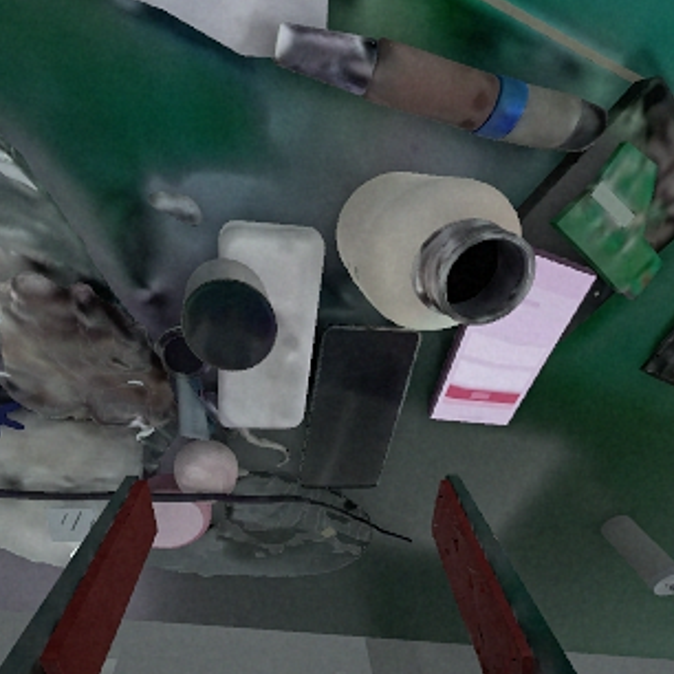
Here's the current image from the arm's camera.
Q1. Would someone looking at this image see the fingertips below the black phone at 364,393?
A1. yes

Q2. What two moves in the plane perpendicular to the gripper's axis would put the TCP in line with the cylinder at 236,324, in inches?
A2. 1.3 in left; 0.7 in up

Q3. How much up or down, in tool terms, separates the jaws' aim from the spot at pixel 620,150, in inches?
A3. 4.2 in up

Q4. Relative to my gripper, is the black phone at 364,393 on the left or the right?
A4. right

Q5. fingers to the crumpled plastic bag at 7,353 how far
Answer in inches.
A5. 8.7 in

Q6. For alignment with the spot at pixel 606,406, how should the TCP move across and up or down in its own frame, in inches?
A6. 11.4 in right; 4.2 in down

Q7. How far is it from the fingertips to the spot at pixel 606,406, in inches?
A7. 14.5 in

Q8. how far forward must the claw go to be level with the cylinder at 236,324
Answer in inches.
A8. 3.8 in

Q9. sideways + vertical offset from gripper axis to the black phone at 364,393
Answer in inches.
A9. 2.1 in right; 2.8 in down

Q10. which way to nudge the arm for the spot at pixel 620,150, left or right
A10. right

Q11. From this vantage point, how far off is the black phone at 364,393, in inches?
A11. 11.5 in

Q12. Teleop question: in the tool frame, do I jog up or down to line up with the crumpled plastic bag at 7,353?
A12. down

